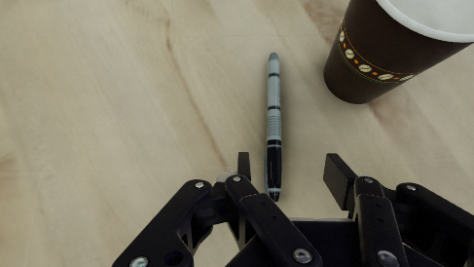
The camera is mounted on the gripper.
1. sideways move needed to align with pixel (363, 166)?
right 7.4 centimeters
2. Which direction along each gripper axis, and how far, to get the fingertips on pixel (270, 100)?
left 0.7 centimeters; up 3.5 centimeters; forward 5.4 centimeters
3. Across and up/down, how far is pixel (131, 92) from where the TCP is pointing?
left 13.3 centimeters; up 4.1 centimeters
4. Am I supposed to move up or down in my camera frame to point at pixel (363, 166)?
down
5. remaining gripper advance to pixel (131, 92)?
6.6 centimeters
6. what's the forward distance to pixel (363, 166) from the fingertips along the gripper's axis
3.2 centimeters
